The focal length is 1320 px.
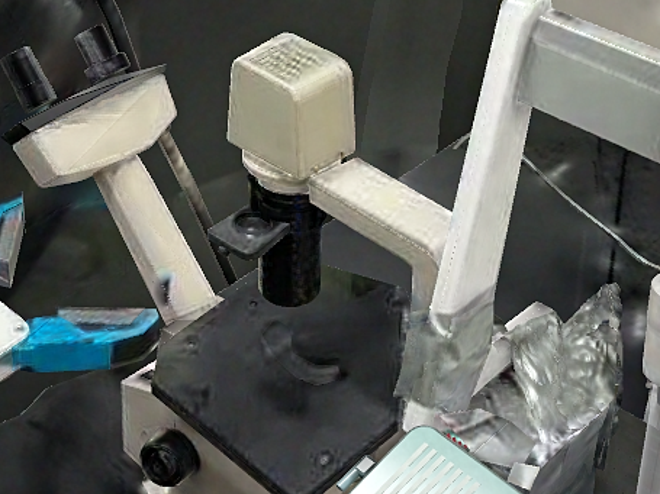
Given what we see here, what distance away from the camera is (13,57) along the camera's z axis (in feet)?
3.35

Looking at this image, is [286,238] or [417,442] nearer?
[417,442]

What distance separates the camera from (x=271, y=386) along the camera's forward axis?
3.241 ft

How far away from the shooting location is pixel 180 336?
1025 mm

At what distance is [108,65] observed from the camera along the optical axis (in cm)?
103.3

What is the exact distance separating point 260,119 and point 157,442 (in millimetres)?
339

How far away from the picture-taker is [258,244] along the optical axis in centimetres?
87.2

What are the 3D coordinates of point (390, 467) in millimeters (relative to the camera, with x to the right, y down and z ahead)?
(30, 109, 652)

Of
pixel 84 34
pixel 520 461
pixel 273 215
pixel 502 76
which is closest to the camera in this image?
pixel 502 76

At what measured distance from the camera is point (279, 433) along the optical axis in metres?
0.95

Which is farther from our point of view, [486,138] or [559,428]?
[559,428]

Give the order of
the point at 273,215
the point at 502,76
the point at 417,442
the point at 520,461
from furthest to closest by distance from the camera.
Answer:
the point at 273,215 → the point at 520,461 → the point at 502,76 → the point at 417,442

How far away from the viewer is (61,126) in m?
1.02

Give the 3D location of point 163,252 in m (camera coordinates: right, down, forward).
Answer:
(-0.135, 0.005, 1.060)

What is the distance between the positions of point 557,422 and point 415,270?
0.14m

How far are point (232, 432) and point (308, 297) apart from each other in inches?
4.40

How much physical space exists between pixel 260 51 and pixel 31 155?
0.26 metres

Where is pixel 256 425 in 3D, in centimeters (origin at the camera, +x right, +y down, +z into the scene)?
(-5.4, 12.9, 95.6)

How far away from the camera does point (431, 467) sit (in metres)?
0.65

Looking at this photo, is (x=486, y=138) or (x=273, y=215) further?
(x=273, y=215)

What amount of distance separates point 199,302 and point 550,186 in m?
0.58

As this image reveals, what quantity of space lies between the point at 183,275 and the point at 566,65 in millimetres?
441

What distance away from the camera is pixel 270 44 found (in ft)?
2.81
